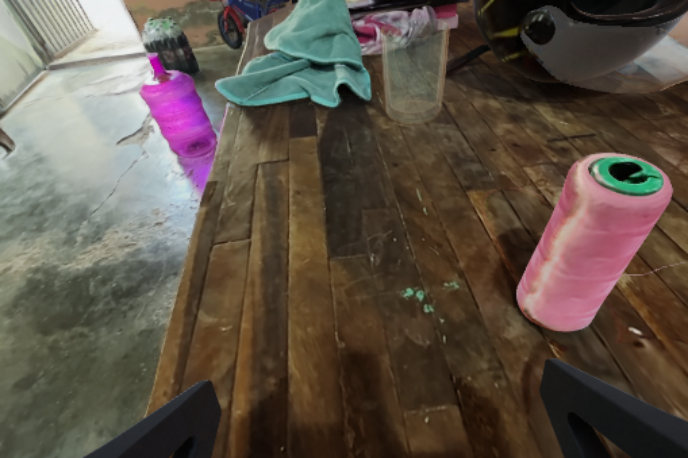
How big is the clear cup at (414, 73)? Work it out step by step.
True size: about 12.4 cm
Opposite edges: (414, 17), (414, 122)
Size in pixels = 122 - 17 = 105 px
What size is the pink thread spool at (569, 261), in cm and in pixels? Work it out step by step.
True size: about 11.4 cm
Opposite edges: (531, 320), (637, 158)
Size in pixels = sqrt((637 - 531)^2 + (320 - 158)^2) = 194 px
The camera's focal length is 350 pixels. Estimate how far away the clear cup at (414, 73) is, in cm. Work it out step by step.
Distance = focal length * true size / size in pixels = 350 * 12.4 / 105 = 41.3 cm
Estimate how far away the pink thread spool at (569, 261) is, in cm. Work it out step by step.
Distance = focal length * true size / size in pixels = 350 * 11.4 / 194 = 20.6 cm
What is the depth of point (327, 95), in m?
0.509
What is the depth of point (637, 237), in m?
0.175
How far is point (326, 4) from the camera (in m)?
0.549
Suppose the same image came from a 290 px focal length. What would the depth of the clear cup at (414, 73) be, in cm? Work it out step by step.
Distance = focal length * true size / size in pixels = 290 * 12.4 / 105 = 34.2 cm
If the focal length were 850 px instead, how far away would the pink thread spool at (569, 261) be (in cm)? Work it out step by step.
Distance = focal length * true size / size in pixels = 850 * 11.4 / 194 = 49.9 cm
